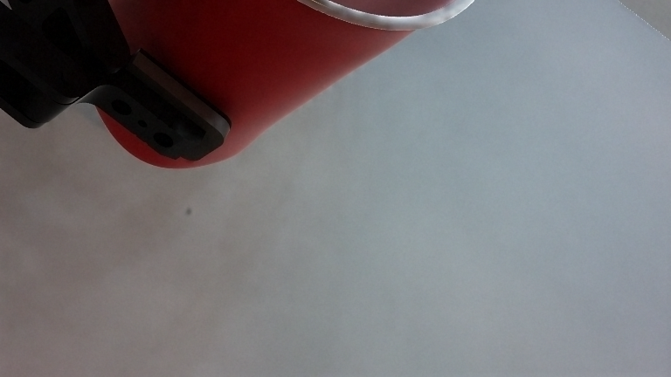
Which lies at the greater depth: the surface at <529, 232> or the surface at <55, 350>?
A: the surface at <529, 232>
B: the surface at <55, 350>
Answer: A
Which is further off, the surface at <454, 180> or the surface at <109, 321>?
A: the surface at <454, 180>
B: the surface at <109, 321>
Answer: A
Estimate the true distance between the surface at <55, 350> and the surface at <655, 114>.
A: 515 mm
B: 318 mm
C: 197 mm
Answer: B
The surface at <655, 114> and the surface at <249, 186>: which is further from the camera?
A: the surface at <655, 114>
B: the surface at <249, 186>
Answer: A
What's the distance from my viewpoint to the surface at <181, 373>?
A: 1219 mm
B: 2602 mm
C: 571 mm
Answer: C
what is distance between the surface at <454, 180> and the surface at <181, 373>
A: 89 mm
B: 158 mm
Answer: B
